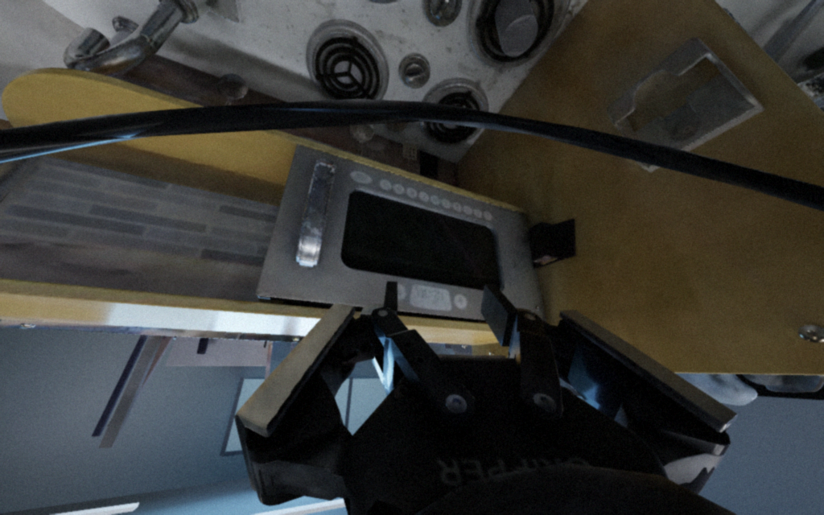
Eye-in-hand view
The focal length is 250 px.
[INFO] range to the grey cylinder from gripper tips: 34.9 centimetres.
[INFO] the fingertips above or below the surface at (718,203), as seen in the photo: Below.
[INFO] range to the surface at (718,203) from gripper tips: 22.8 centimetres.
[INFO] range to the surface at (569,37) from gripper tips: 43.6 centimetres.
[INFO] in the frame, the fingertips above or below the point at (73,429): Above.
